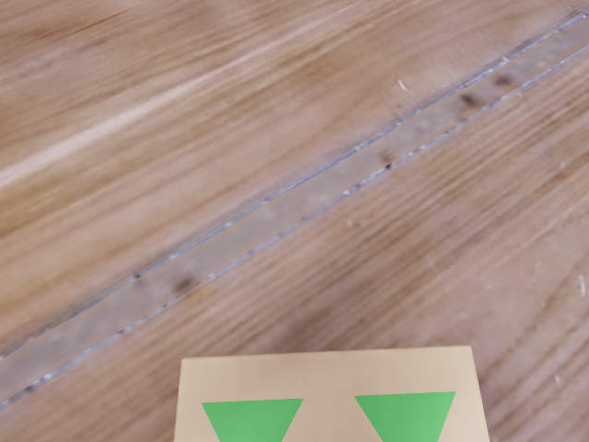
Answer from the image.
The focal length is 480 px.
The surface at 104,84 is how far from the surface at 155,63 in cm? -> 3
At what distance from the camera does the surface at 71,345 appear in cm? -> 20
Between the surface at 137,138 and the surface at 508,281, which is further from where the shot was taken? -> surface at 137,138
